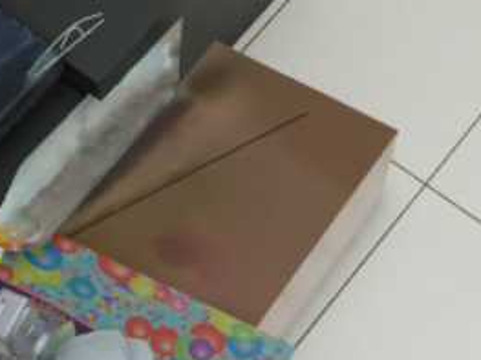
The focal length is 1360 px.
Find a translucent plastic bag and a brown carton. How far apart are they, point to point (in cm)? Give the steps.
Translucent plastic bag: pixel (26, 207), depth ≈ 147.2 cm
Brown carton: pixel (207, 192), depth ≈ 150.6 cm
Gap across the image ≈ 19.4 cm
Depth gap = 150.6 - 147.2 = 3.4 cm
Distance = √(gap across the image² + depth gap²) = √(19.4² + 3.4²) = 19.7 cm
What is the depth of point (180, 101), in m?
1.543
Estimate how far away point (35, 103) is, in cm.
154.1
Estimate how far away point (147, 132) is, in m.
1.528
